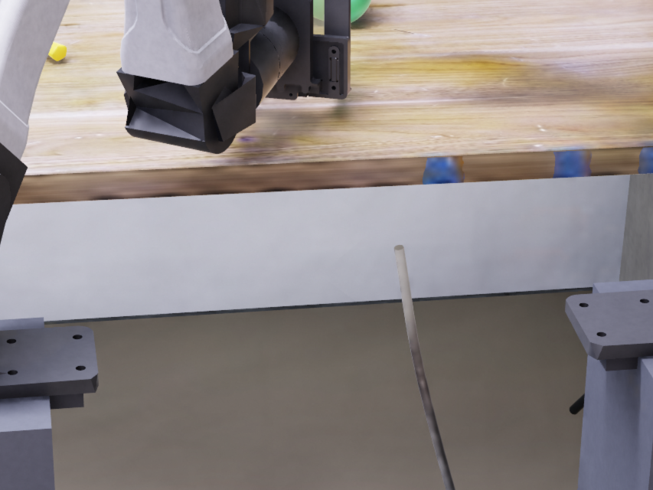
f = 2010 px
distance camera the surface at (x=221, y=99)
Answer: ~1.39 m
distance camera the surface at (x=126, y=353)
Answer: ~3.05 m
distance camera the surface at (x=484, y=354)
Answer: ~3.06 m
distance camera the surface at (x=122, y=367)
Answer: ~3.01 m
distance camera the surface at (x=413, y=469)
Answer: ~2.75 m
